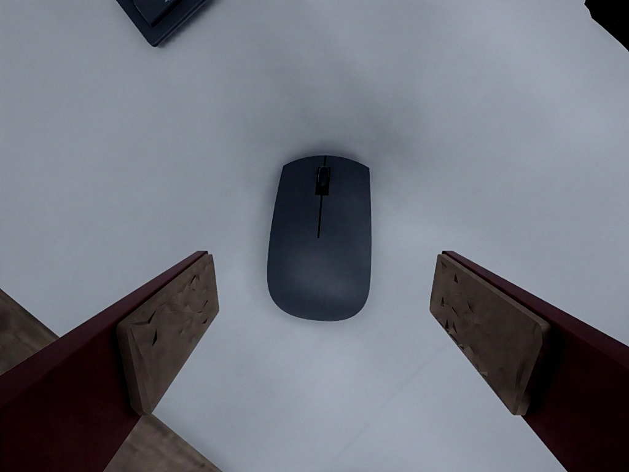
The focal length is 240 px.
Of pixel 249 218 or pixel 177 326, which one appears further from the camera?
pixel 249 218

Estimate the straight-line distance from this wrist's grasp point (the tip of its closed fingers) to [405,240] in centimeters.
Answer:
10.3

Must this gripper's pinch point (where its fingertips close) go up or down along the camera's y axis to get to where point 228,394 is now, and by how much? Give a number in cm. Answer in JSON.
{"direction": "down", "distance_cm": 9.8}

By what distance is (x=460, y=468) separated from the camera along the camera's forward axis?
178mm

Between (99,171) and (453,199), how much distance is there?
0.241 metres

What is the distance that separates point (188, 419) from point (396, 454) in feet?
0.505

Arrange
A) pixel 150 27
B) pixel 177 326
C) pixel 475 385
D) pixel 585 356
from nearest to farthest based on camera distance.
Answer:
pixel 585 356 < pixel 177 326 < pixel 150 27 < pixel 475 385

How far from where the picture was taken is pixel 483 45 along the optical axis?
160 mm

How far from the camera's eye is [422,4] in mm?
157

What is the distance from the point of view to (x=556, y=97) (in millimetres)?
162

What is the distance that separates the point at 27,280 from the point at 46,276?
0.014 meters

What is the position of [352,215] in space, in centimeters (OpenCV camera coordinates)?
(2.2, -1.2, 13.8)

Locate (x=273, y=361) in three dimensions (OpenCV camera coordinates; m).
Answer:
(-0.029, 0.089, 0.171)

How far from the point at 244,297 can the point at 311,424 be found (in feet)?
0.346

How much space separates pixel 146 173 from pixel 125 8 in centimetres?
9.9

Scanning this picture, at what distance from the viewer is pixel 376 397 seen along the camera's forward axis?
174 millimetres

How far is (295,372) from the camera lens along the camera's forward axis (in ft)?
0.563

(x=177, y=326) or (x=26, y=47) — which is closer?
(x=177, y=326)

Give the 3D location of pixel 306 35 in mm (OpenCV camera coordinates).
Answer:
(-5, -132, 157)

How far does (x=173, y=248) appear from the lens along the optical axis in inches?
6.49

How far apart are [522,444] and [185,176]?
31.1 centimetres

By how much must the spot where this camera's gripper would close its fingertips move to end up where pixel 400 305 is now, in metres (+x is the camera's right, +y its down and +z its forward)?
(0.057, 0.033, 0.086)

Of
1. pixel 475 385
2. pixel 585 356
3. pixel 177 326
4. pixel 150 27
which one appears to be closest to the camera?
pixel 585 356

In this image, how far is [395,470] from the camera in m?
0.178

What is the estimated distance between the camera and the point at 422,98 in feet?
0.529

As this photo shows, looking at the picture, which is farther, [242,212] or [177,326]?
[242,212]

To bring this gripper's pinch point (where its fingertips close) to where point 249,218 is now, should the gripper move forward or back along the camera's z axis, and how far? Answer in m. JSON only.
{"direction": "forward", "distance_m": 0.080}
